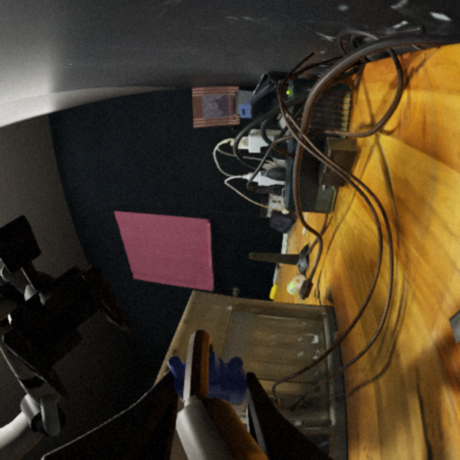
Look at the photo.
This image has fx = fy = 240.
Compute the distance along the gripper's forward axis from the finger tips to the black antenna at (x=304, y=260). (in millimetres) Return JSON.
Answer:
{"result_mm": 352}
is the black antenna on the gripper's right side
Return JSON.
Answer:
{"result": true}
